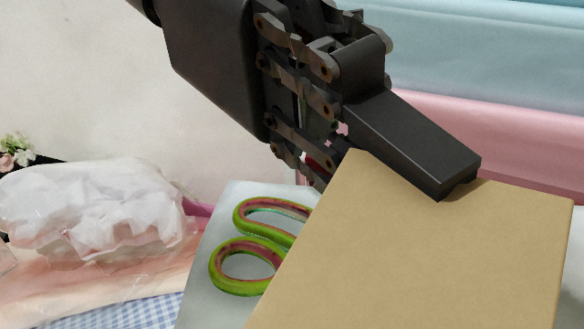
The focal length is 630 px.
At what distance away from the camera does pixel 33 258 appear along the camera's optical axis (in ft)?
3.892

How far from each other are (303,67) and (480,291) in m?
0.130

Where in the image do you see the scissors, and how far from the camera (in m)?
[259, 235], 0.410 m

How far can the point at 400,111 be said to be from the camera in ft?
0.859

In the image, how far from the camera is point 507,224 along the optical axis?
0.756 feet

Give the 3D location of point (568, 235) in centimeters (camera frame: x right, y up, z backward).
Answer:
(9.9, -2.5, -22.5)

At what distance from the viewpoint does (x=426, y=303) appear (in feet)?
0.679

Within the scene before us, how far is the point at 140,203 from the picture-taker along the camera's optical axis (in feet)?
3.597

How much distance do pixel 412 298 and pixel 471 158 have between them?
0.209ft

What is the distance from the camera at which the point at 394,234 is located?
9.09 inches

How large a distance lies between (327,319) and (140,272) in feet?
3.089

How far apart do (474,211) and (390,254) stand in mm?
39

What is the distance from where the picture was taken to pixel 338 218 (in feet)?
0.784

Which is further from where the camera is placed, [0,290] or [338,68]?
[0,290]

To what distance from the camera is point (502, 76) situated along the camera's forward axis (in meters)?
0.790

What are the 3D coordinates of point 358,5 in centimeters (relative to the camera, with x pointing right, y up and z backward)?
(8.3, 20.0, -79.6)

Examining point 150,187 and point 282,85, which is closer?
point 282,85

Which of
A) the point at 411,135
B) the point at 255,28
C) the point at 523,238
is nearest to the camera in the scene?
the point at 523,238
